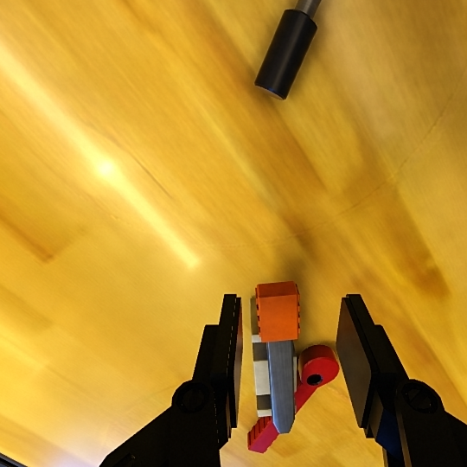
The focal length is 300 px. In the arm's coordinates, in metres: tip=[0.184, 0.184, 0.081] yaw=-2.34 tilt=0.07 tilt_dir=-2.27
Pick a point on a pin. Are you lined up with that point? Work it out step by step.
Pin: pixel (274, 82)
Where the gripper would land: (273, 242)
Offset right in the picture ≈ -0.003 m
Offset up in the picture ≈ 0.097 m
Picture right, in the arm's axes = (cos(yaw), sin(yaw)) = (cos(-2.34), sin(-2.34)) = (-0.696, -0.718)
Picture up, in the arm's axes = (-sin(yaw), cos(yaw)) = (0.718, -0.696)
Move = offset right × picture right + offset up × picture up = -0.003 × (-0.696, -0.718) + 0.097 × (0.718, -0.696) = (0.072, -0.065) m
Target = tip + move = (0.184, 0.184) + (0.072, -0.065) = (0.256, 0.119) m
Distance to move = √(0.072² + (-0.065)²) = 0.097 m
Lined up (within 0.02 m)? 0.097 ≥ 0.02, so no
